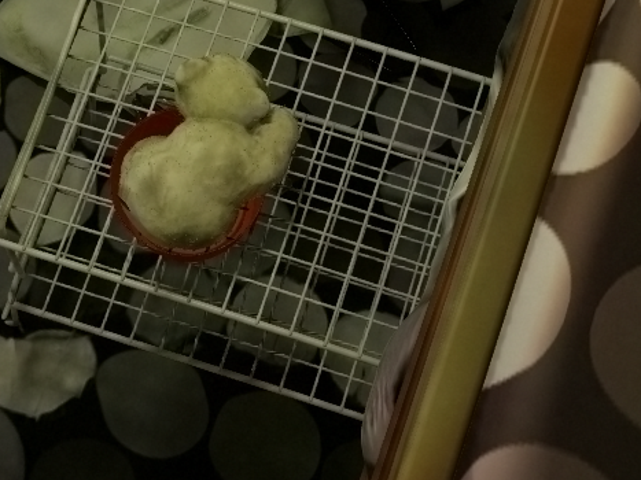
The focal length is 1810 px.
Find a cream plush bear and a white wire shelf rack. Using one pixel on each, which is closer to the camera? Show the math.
Cream plush bear: at (234, 152), depth ~ 131.3 cm
White wire shelf rack: at (13, 303), depth ~ 156.6 cm
Depths: 131.3 < 156.6
Answer: cream plush bear
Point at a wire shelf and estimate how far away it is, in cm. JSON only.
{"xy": [2, 207], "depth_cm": 140.8}
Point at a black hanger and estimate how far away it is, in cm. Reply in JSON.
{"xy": [398, 33], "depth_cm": 180.3}
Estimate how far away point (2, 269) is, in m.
1.77
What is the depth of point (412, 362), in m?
0.88
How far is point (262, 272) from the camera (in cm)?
172.4
